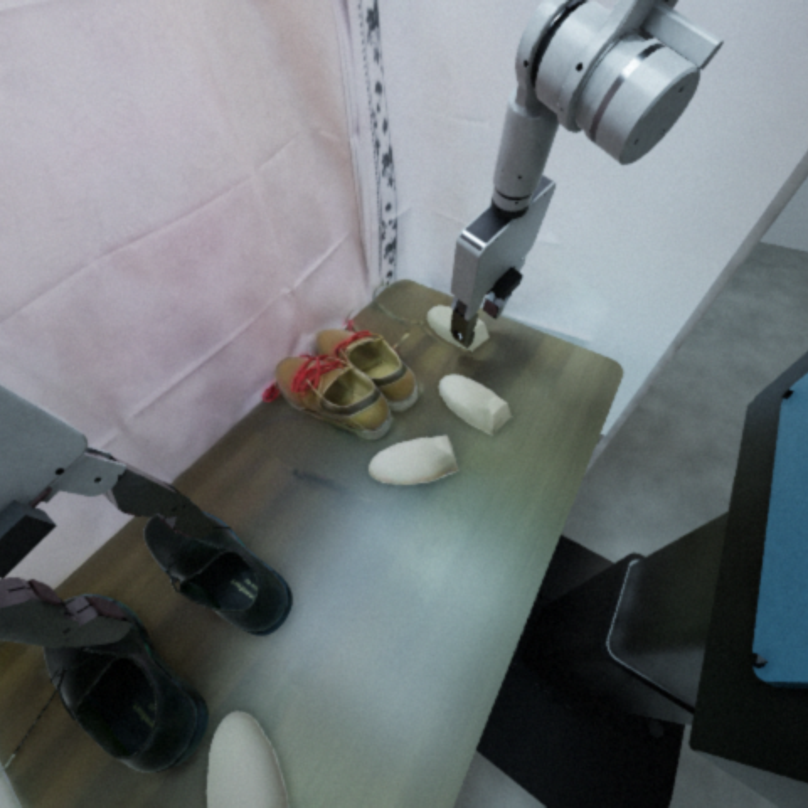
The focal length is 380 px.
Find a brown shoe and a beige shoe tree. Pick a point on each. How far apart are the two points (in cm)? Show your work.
Brown shoe: at (339, 401), depth ≈ 71.0 cm
Beige shoe tree: at (382, 467), depth ≈ 62.4 cm
Difference in the image plane ≈ 13.9 cm
Depth difference = 71.0 - 62.4 = 8.6 cm
Distance = √(difference in the image plane² + depth difference²) = √(13.9² + 8.6²) = 16.3 cm
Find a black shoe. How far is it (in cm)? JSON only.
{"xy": [217, 588], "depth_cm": 54.6}
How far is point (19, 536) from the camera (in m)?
0.253
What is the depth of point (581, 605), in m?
0.604
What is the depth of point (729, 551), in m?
0.269
